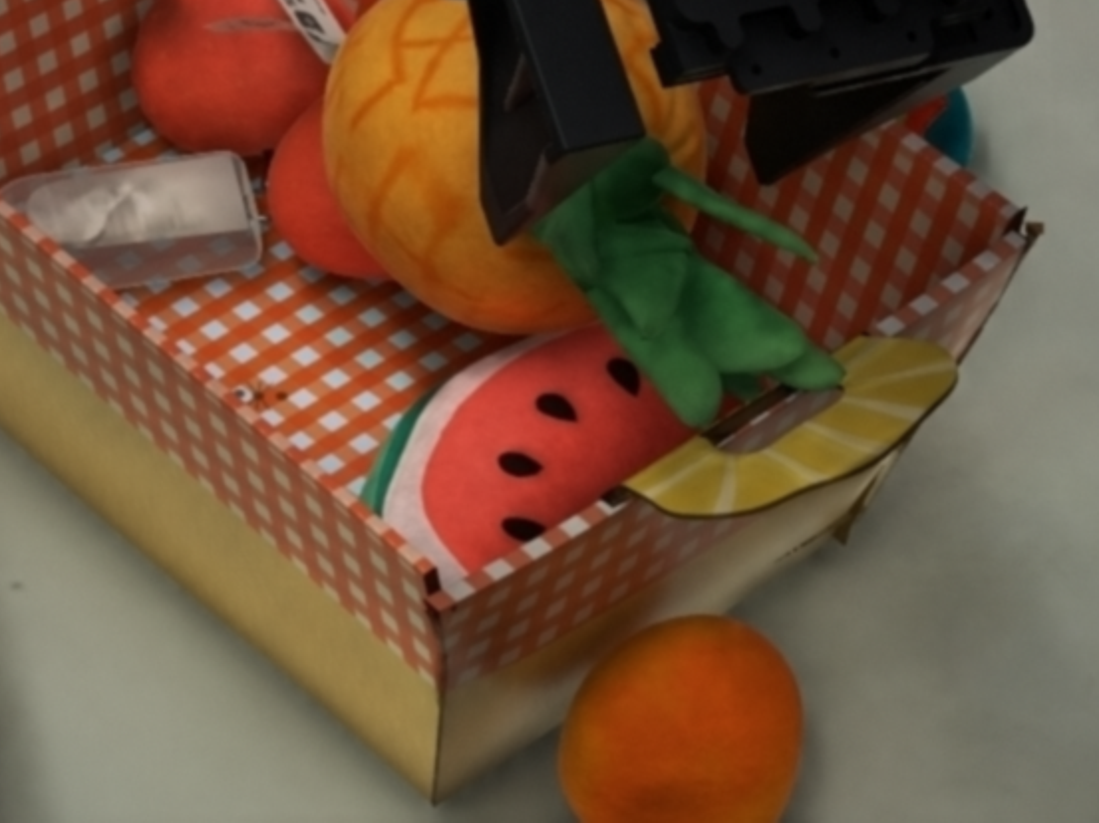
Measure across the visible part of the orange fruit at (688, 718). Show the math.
Physical span ≈ 5.3 cm
Opposite edges: (566, 718), (802, 718)
Span in pixels = 802 - 566 = 236 px
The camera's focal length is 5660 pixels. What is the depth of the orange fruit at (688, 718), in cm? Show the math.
Depth = focal length * physical span / span in pixels = 5660 * 5.3 / 236 = 127.1 cm
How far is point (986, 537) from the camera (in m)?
1.353
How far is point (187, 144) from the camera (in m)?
1.411
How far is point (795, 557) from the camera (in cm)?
133.8
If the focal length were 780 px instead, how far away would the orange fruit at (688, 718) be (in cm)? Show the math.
Depth = focal length * physical span / span in pixels = 780 * 5.3 / 236 = 17.5 cm
